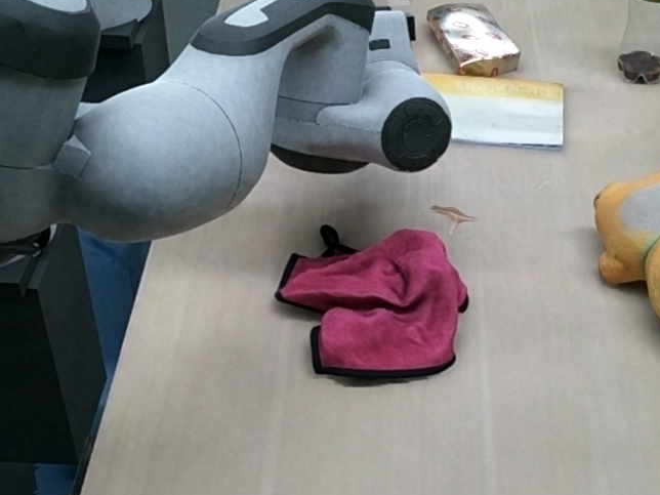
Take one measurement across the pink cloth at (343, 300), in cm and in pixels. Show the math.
Actual span ≈ 18.5 cm
Endpoints: (275, 297), (467, 307)
Span in the image = √((467 - 275)² + (307 - 297)²) = 192 px
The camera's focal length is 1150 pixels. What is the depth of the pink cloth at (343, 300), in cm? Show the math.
Distance = focal length · actual span / span in the image = 1150 · 18.5 / 192 = 110.8 cm
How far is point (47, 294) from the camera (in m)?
1.169
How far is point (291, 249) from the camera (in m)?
1.187
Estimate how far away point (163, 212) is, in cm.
76.9
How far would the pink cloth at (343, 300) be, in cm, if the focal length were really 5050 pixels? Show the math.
Distance = focal length · actual span / span in the image = 5050 · 18.5 / 192 = 486.6 cm
